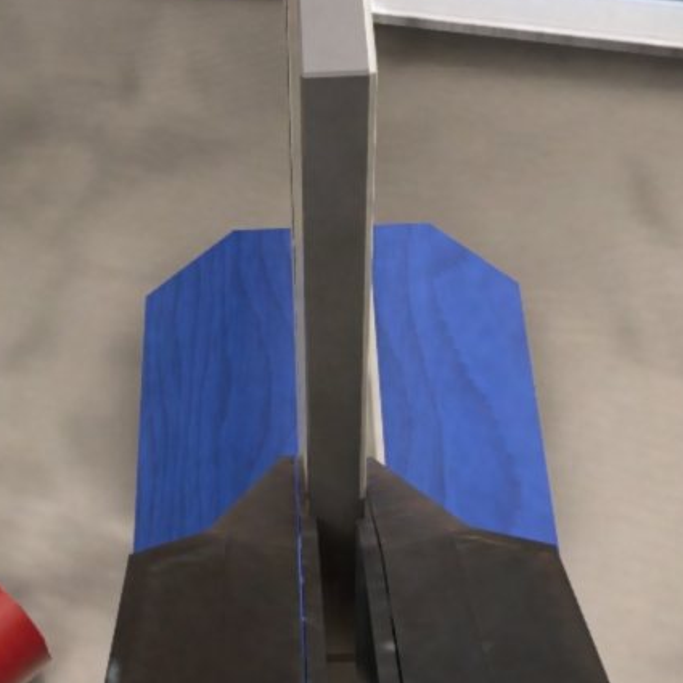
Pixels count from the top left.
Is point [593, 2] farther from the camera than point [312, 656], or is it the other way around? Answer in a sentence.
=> For point [593, 2] versus point [312, 656], the deeper object is point [593, 2].
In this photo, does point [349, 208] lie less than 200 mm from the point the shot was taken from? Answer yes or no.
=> Yes
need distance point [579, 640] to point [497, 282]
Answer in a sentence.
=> The real-world distance between point [579, 640] and point [497, 282] is approximately 180 mm.
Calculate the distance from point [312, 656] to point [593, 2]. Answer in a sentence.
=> distance from point [312, 656] to point [593, 2] is roughly 257 mm
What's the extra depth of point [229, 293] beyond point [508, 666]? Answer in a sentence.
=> Relative to point [508, 666], point [229, 293] is further back by 165 mm.
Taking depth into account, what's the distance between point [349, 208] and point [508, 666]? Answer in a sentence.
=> The direct distance between point [349, 208] and point [508, 666] works out to 27 mm.
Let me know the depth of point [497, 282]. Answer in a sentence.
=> Looking through the camera, point [497, 282] is about 267 mm away.
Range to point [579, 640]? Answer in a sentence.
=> Point [579, 640] appears at a camera distance of 90 mm.
